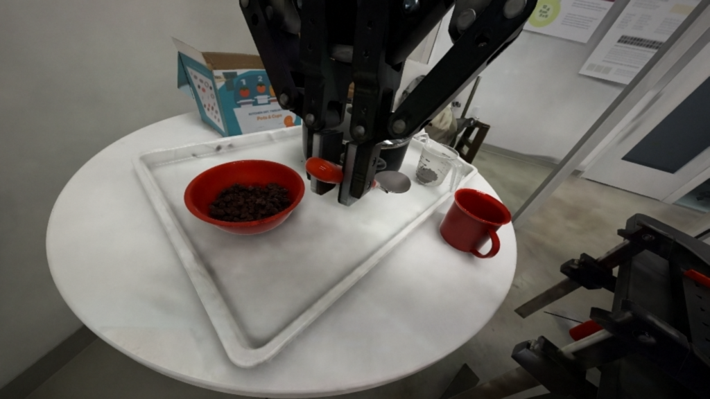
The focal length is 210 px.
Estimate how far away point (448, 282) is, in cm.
32.0
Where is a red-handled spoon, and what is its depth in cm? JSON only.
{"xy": [328, 170], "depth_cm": 10.2}
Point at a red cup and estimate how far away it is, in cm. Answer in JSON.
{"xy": [467, 221], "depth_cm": 33.7}
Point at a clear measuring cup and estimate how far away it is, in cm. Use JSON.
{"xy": [427, 171], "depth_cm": 48.8}
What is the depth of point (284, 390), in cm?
19.8
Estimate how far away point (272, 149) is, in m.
0.529
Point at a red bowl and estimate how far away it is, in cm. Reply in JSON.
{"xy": [210, 179], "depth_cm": 33.6}
